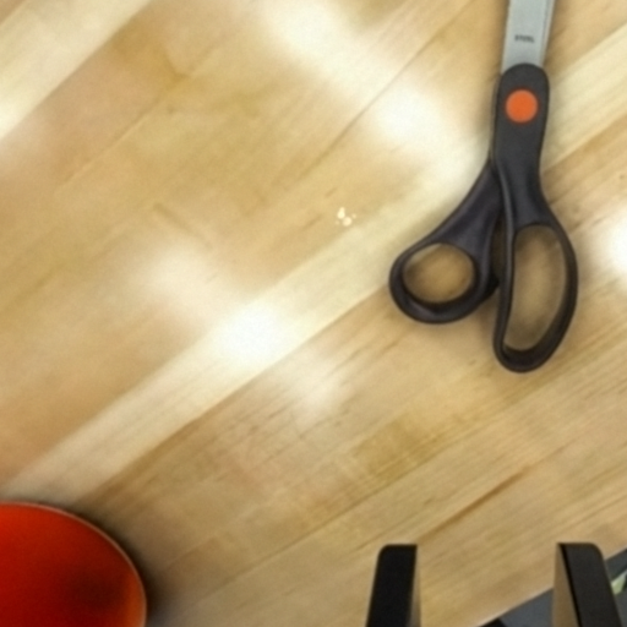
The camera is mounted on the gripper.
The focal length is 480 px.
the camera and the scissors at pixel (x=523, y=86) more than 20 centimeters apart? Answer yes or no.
No
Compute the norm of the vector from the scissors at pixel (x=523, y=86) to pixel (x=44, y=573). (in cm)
About 26.4 centimeters apart.
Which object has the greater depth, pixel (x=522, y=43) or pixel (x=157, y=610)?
The farther one is pixel (x=157, y=610).
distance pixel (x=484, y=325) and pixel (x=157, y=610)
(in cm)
approx 22.7 centimeters
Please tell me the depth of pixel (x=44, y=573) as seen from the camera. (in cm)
Around 25.8 centimeters.
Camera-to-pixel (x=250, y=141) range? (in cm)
It's about 18.6 centimeters away.
